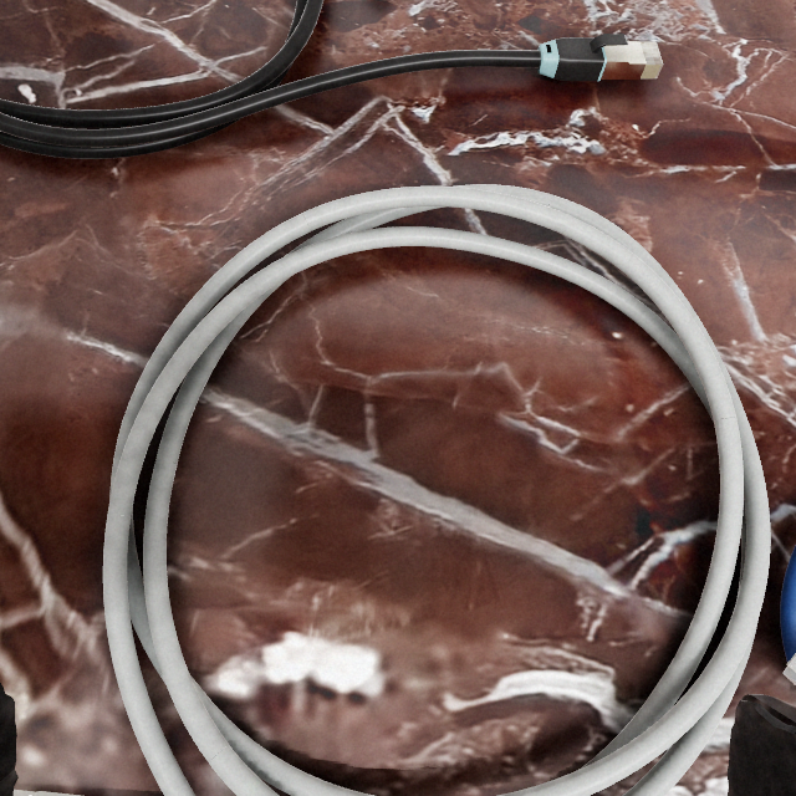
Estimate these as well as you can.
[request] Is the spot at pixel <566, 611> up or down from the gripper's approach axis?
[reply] Move down.
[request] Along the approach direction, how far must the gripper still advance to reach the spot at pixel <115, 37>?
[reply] Roughly 21.4 cm ahead of the tips.
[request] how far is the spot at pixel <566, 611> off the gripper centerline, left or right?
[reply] Just about 5.1 cm right.
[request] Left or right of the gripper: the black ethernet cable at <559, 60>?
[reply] Right, I think.
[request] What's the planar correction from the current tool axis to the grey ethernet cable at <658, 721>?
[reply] It's 6.9 cm right and 6.6 cm down.
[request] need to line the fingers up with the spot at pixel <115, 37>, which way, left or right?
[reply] Going by the photo, left.
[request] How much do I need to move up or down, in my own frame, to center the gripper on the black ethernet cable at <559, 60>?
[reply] Move 11.0 cm up.
